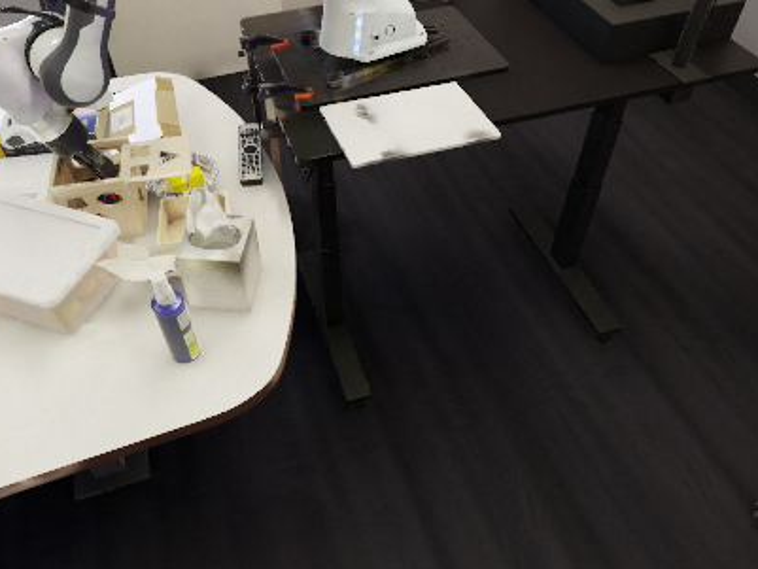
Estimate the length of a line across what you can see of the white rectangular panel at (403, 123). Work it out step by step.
Physical span ≈ 28.9 cm
Edges: (334, 138), (477, 109)
Span in the image = sqrt((477 - 334)^2 + (138 - 109)^2) = 146 px
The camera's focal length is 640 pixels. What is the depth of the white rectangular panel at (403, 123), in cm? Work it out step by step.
Distance = focal length * physical span / span in the image = 640 * 28.9 / 146 = 126.7 cm
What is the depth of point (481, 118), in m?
1.235
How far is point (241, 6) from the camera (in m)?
2.881
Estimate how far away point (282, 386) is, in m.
1.930
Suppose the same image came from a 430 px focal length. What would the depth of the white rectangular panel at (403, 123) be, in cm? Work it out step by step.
Distance = focal length * physical span / span in the image = 430 * 28.9 / 146 = 85.1 cm
